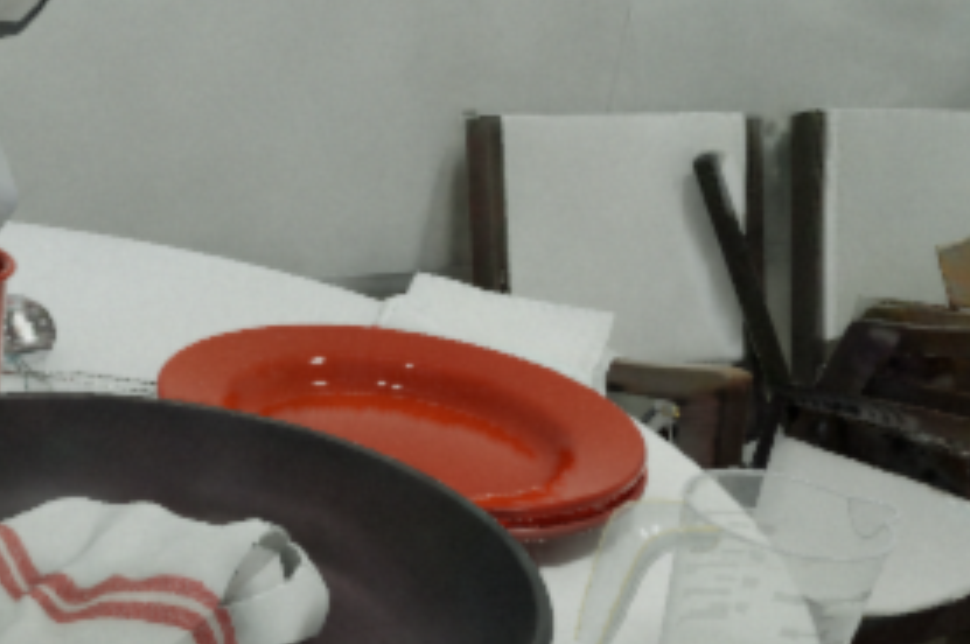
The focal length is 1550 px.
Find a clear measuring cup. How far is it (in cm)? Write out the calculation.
Position in the image: (744, 596)
Opposite edges: (605, 526), (853, 636)
Span in pixels = √((853 - 605)² + (636 - 526)²) = 271 px
Physical span ≈ 10.5 cm
Depth = focal length · physical span / span in pixels = 1550 · 10.5 / 271 = 60.1 cm
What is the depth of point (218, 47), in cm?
151.5
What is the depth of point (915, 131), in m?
2.077
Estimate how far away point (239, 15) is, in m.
1.512
